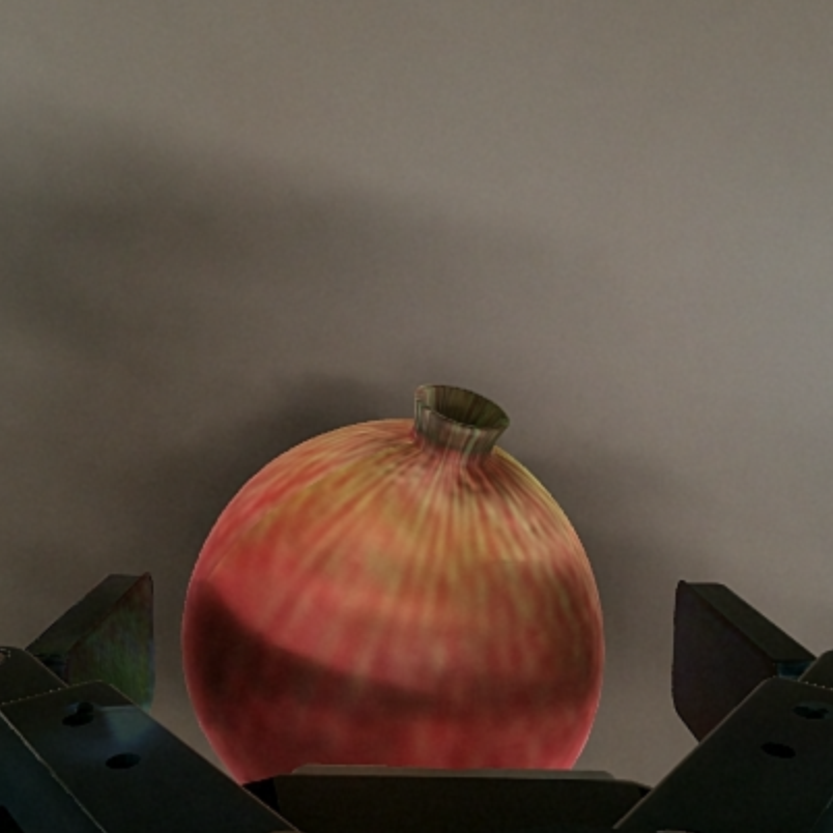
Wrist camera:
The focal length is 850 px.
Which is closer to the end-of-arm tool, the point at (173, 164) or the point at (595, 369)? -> point at (595, 369)
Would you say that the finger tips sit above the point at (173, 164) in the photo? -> no
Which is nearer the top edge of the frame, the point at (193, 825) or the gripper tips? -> the gripper tips
